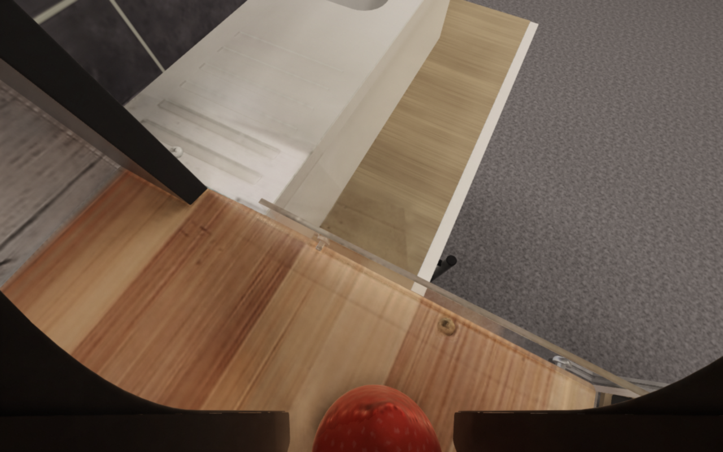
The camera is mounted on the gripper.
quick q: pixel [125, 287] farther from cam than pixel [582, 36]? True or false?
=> False
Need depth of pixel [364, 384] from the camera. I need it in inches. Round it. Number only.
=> 4
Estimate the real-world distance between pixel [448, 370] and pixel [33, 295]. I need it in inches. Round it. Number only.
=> 7
